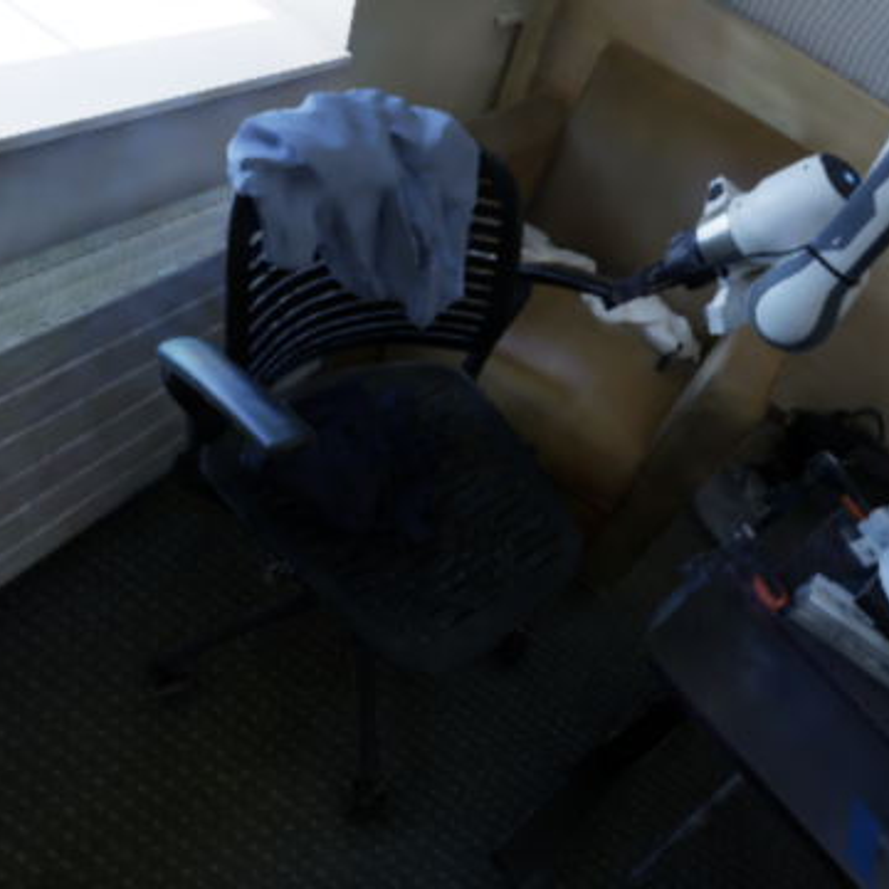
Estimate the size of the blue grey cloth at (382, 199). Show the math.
Actual size ≈ 31.7 cm
Opposite edges: (234, 136), (466, 235)
Apparent size = √((466 - 234)² + (235 - 136)²) = 252 px
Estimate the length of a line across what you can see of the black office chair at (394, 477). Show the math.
Actual size ≈ 55.4 cm
Opposite edges: (180, 452), (562, 497)
Apparent size = √((562 - 180)² + (497 - 452)²) = 385 px
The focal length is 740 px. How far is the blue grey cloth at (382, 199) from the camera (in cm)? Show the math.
Distance from the camera = focal length × actual size / apparent size = 740 × 31.7 / 252 = 93.1 cm
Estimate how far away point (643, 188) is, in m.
1.630
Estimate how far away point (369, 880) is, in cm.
116.6
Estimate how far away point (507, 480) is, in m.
1.198
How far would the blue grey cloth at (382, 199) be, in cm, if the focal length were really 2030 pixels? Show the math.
Distance from the camera = focal length × actual size / apparent size = 2030 × 31.7 / 252 = 255.4 cm
